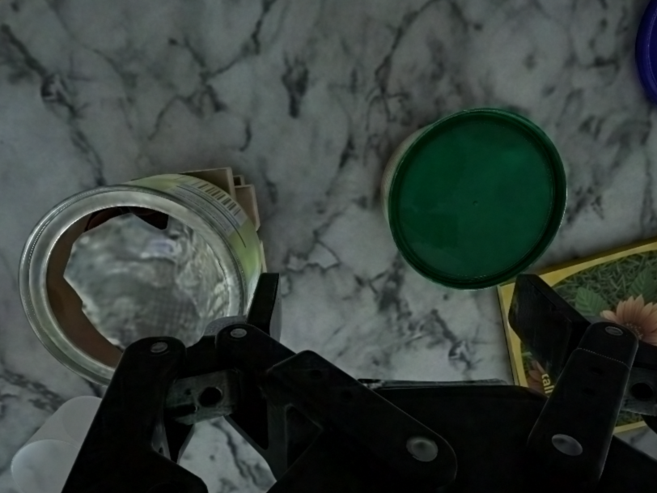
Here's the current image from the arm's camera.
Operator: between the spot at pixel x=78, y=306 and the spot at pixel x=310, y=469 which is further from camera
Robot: spot at pixel x=78, y=306
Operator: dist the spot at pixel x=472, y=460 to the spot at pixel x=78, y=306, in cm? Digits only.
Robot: 18.8
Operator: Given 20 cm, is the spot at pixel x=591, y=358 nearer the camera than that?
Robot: yes
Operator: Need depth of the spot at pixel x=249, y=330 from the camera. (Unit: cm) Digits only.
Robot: 11.3
